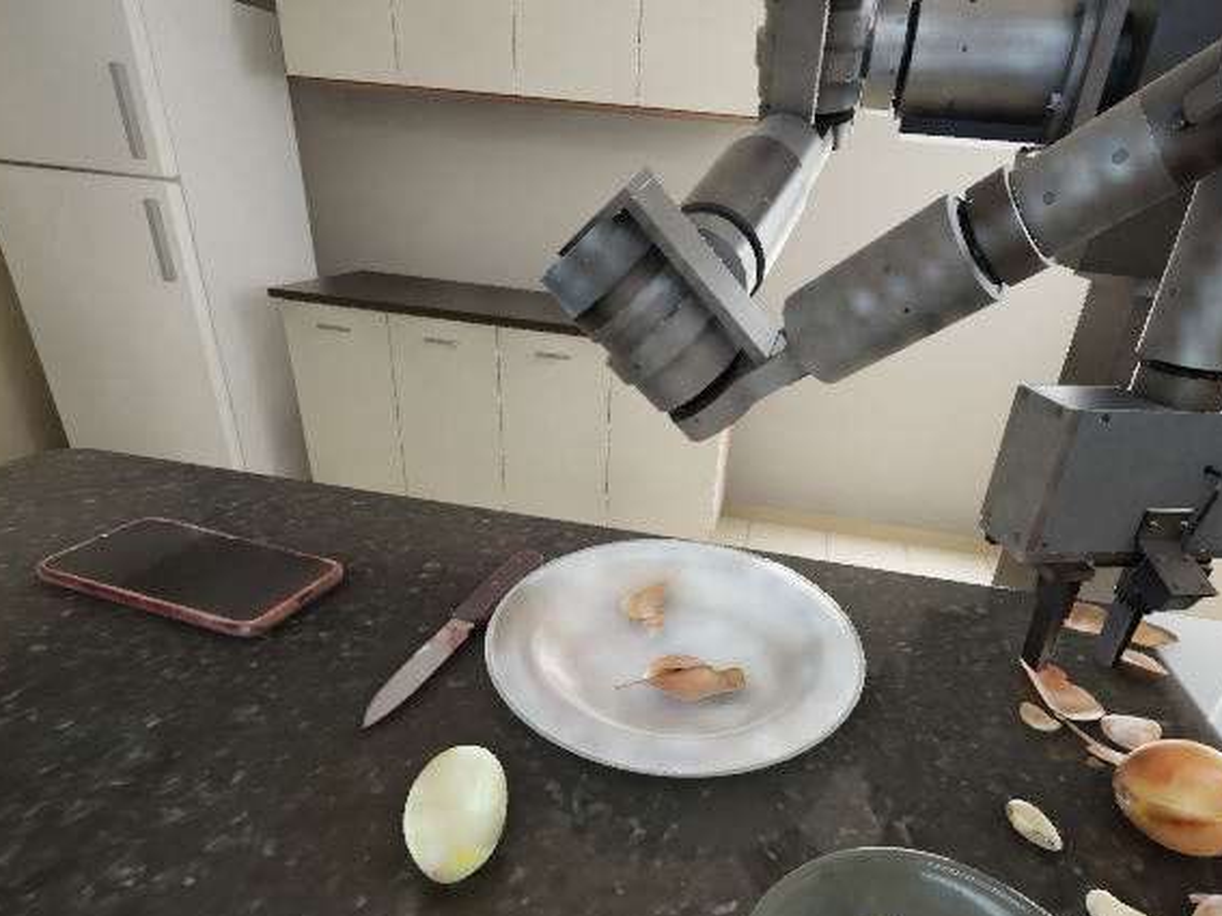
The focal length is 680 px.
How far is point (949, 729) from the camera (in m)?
0.401
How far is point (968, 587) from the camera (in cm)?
55.1
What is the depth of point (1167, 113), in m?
0.268
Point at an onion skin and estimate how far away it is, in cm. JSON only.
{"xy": [1078, 703], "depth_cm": 42.3}
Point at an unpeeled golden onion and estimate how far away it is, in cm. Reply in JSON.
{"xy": [1205, 787], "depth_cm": 31.2}
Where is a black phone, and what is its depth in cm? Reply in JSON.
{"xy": [251, 583], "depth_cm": 45.2}
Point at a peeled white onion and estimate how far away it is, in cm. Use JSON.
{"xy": [462, 822], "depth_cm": 28.2}
